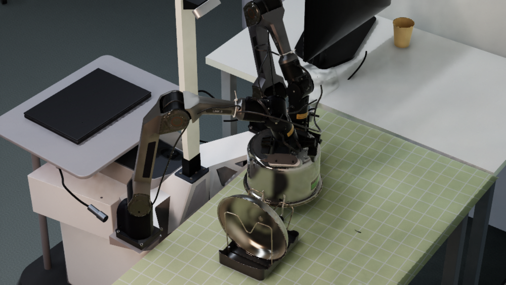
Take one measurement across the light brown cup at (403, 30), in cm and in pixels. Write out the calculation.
Real size ≈ 10.6 cm
Endpoints: (403, 17), (403, 47)
Size in the image = 47 − 17 = 30 px
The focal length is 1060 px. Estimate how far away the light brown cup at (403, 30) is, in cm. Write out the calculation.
Depth = focal length × real size ÷ size in the image = 1060 × 10.6 ÷ 30 = 374.5 cm
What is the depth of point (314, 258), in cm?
280.1
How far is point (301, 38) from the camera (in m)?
3.688
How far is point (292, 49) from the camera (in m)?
3.654
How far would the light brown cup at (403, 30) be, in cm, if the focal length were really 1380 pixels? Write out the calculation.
Depth = focal length × real size ÷ size in the image = 1380 × 10.6 ÷ 30 = 487.6 cm
